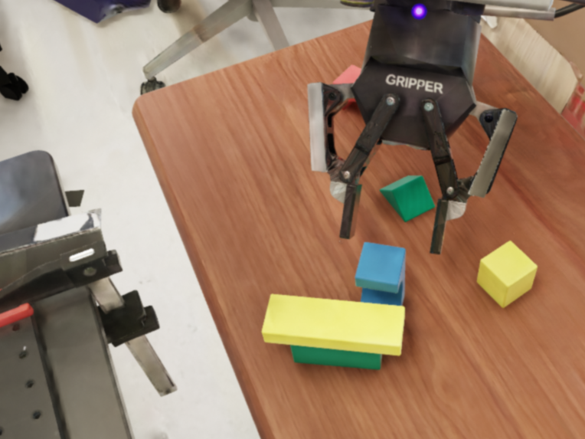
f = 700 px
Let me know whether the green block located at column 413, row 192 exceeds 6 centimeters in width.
no
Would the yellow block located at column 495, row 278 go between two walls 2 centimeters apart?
no
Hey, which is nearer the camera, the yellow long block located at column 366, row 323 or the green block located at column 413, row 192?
the yellow long block
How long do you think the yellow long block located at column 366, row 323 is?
roughly 9.0 centimeters
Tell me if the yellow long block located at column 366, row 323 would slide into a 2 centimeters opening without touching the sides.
no
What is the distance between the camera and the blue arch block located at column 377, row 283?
roughly 45.3 centimeters
